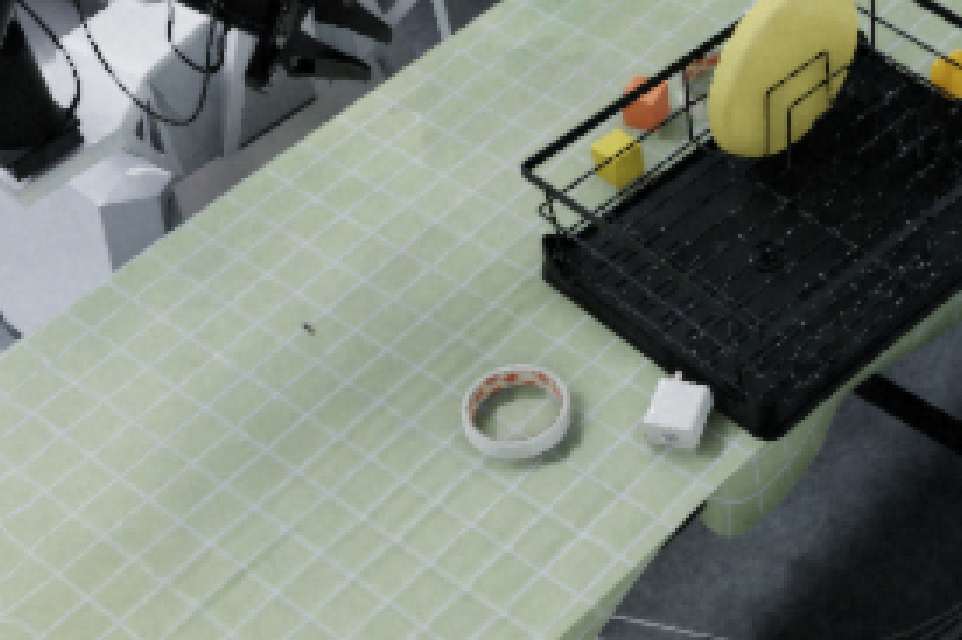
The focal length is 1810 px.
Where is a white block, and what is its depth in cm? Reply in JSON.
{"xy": [673, 428], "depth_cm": 148.4}
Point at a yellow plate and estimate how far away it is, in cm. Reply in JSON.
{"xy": [736, 96], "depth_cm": 158.2}
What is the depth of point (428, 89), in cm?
181.1
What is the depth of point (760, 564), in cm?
225.6
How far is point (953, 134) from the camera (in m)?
1.704
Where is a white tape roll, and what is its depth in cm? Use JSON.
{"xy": [526, 445], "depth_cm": 149.5}
